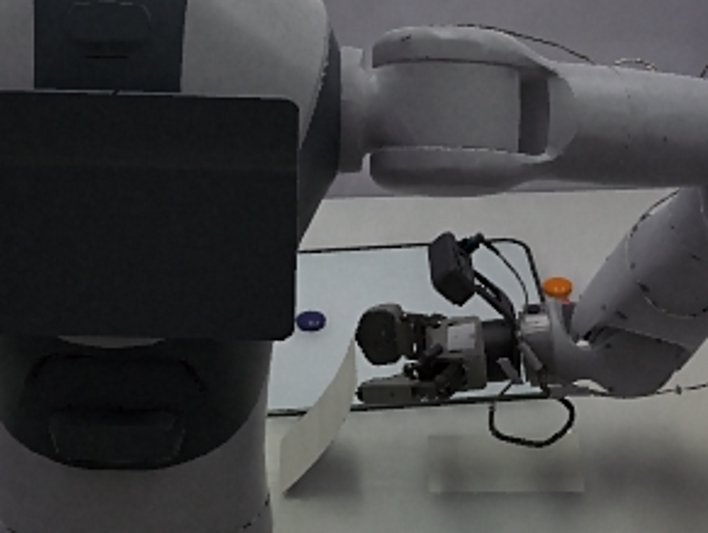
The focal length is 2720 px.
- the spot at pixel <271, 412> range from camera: 2.60 meters
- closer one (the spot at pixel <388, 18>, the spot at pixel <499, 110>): the spot at pixel <499, 110>
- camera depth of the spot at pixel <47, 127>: 1.88 meters
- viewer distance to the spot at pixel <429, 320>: 2.48 meters
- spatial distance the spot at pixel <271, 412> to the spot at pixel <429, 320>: 0.21 meters
